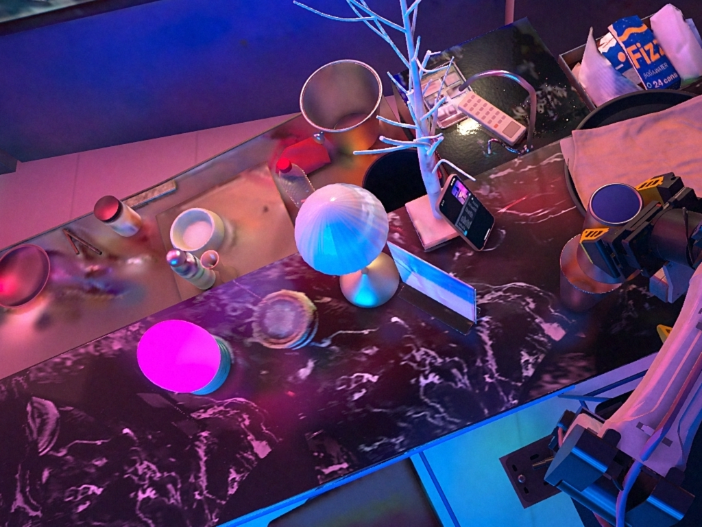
**Question:** Distance from camera: which is greater, the silver ice bucket near (347, 119) or the mushroom-shaped lamp near (343, 245)?
[a] the mushroom-shaped lamp
[b] the silver ice bucket
**Answer:** b

**Question:** From this vantage point, how far off is the menu stand near (429, 283)?
[a] 93.8 centimetres
[b] 149.6 centimetres
**Answer:** a

**Question:** What is the depth value of the white tree ornament near (427, 223)?
[a] 52.8 centimetres
[b] 106.5 centimetres
**Answer:** b

**Question:** Say which is nearer to the lens: the surface at (653, 228) or the silver tap near (520, 80).
[a] the surface at (653, 228)
[b] the silver tap near (520, 80)
**Answer:** a

